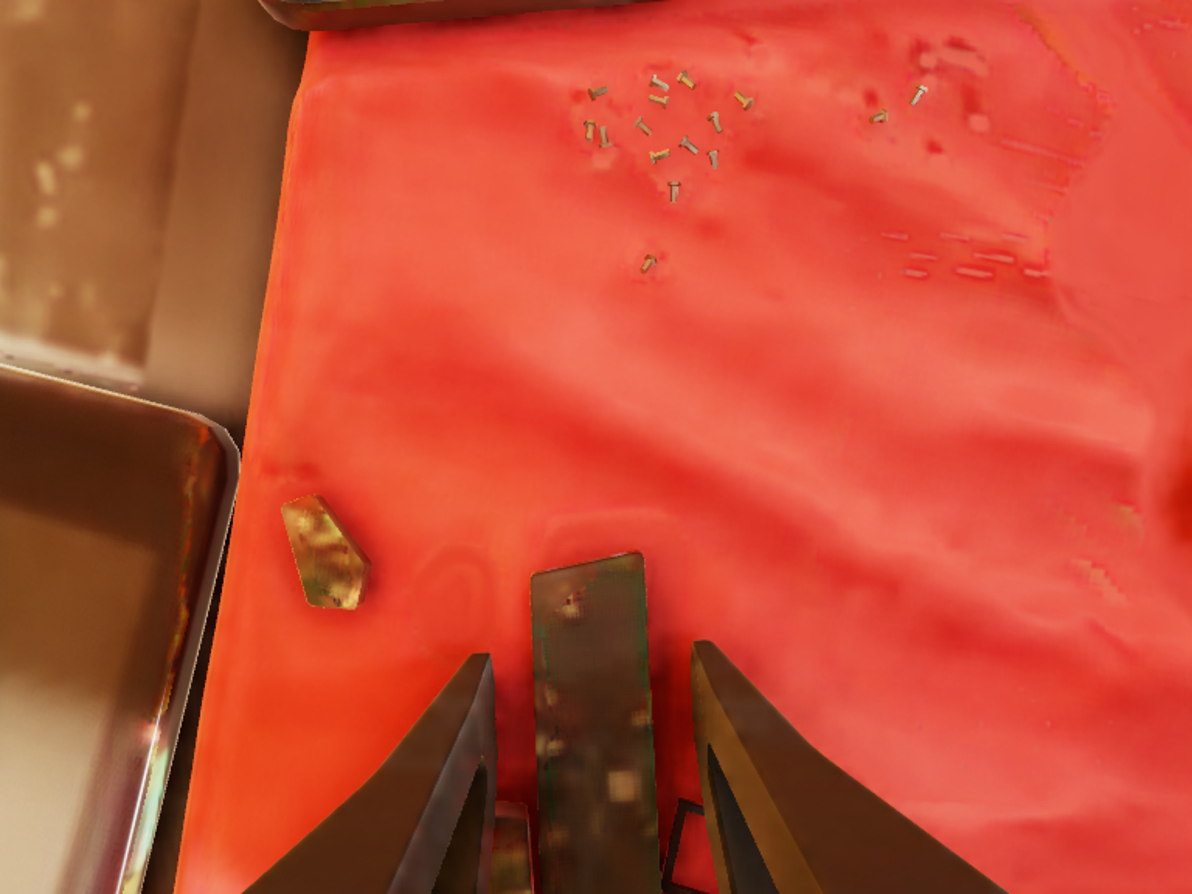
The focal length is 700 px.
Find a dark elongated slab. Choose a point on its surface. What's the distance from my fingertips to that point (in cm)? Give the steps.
Where the fingertips would meet: at (592, 676), depth: about 11.0 cm
Dark elongated slab: at (571, 731), depth: about 10.6 cm
Ahead = object depth - fingertip depth = 10.6 - 11.0 = -0.4 cm
Right of the fingertips: about -0.3 cm
Down from the fingertips: about 0.7 cm
Total distance = sqrt(ahead^2 + right^2 + down^2) = sqrt((-0.4)^2 + (-0.3)^2 + 0.7^2) = 0.9 cm
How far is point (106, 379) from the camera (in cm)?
13.3
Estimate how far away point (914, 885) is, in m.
0.054
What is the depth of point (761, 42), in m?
0.117
